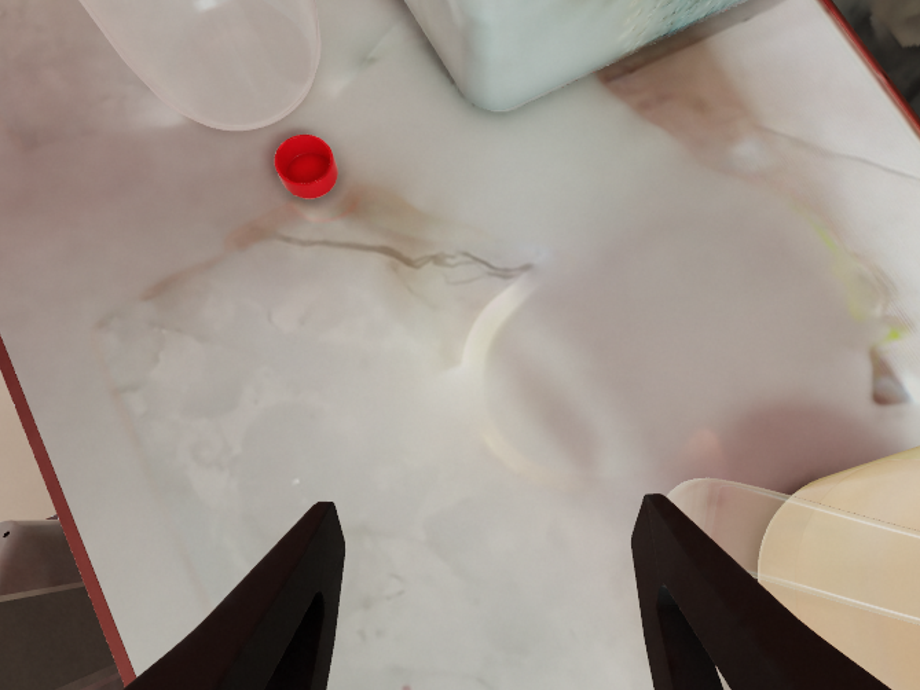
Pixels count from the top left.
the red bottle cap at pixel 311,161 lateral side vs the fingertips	Left.
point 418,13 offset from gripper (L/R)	Left 35 millimeters.
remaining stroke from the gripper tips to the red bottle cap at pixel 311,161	247 millimeters.
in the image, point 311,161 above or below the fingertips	Above.
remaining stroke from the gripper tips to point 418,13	308 millimeters.
